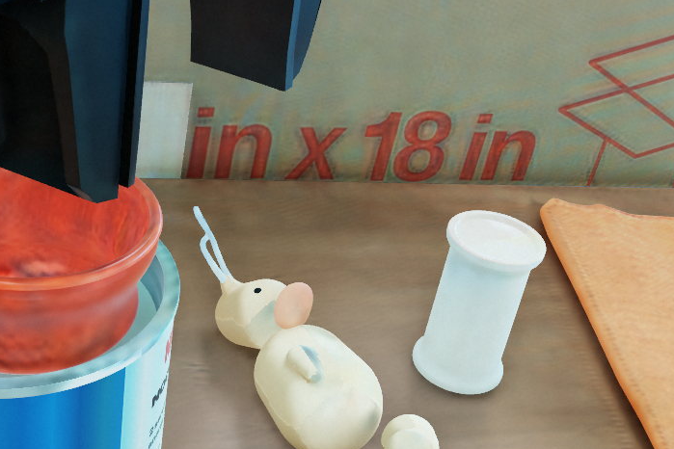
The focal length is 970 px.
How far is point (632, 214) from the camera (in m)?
0.40
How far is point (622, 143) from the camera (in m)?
0.43
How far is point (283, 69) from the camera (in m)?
0.19
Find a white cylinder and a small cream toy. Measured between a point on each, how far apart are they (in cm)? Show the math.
White cylinder: at (494, 271), depth ≈ 27.5 cm
Small cream toy: at (318, 392), depth ≈ 25.2 cm
Offset in the image plane ≈ 5.9 cm
Depth offset = 27.5 - 25.2 = 2.3 cm
Straight-line distance = √(offset in the image plane² + depth offset²) = √(5.9² + 2.3²) = 6.3 cm
